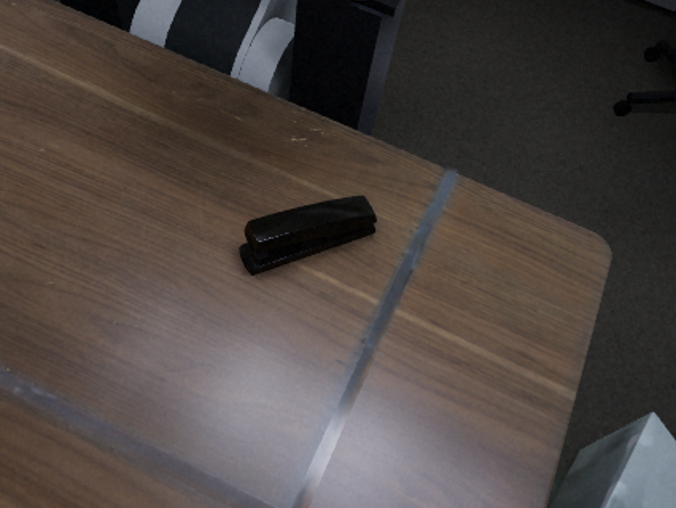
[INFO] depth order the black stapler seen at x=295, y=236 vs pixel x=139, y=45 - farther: Pixel x=139, y=45
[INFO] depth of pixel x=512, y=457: 590 mm
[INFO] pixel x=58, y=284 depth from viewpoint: 624 mm
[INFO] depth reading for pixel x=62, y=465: 533 mm
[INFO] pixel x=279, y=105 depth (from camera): 795 mm
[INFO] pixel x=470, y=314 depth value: 668 mm
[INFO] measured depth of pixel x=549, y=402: 626 mm
